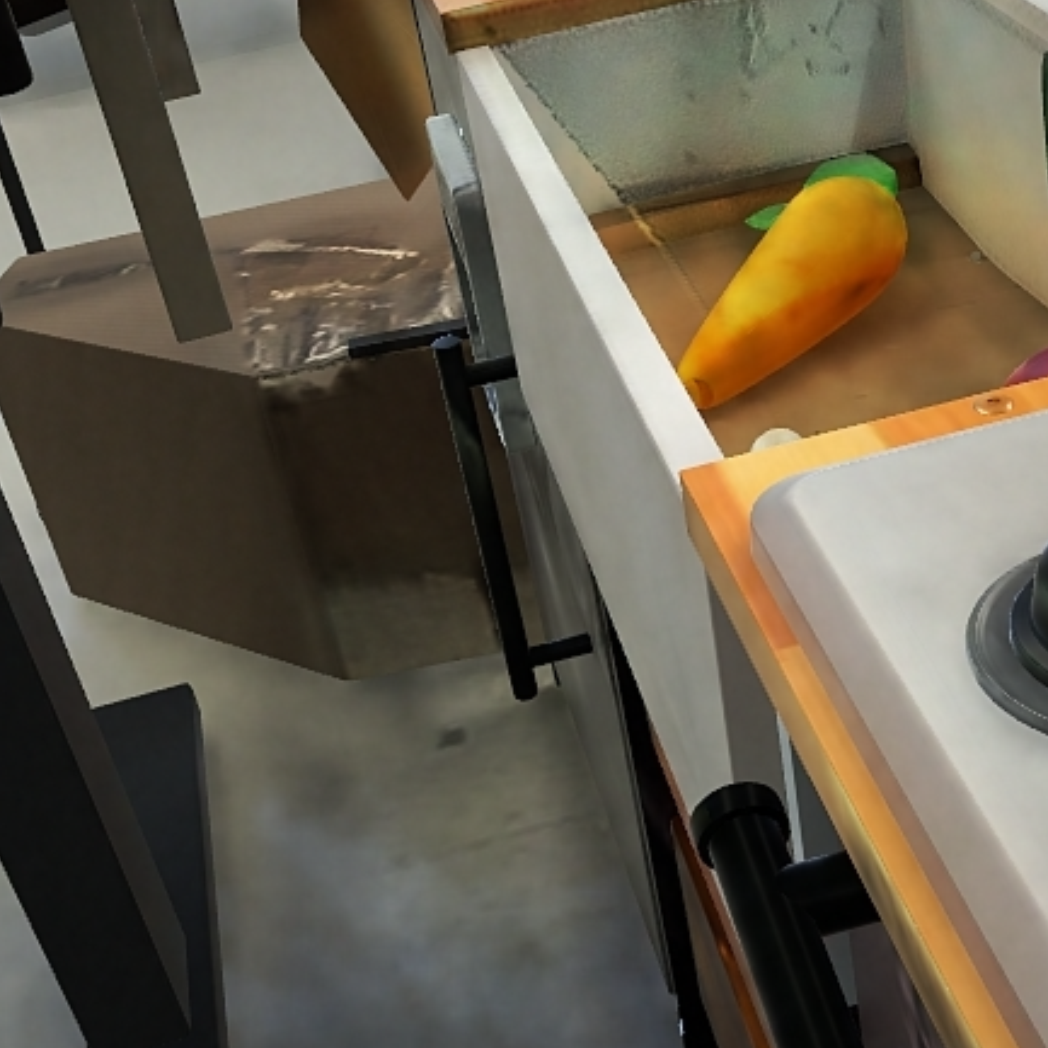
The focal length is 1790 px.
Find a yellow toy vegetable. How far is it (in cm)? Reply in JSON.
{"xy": [833, 228], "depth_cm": 56.4}
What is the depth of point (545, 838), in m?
1.073
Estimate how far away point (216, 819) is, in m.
1.137
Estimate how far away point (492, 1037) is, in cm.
95.2
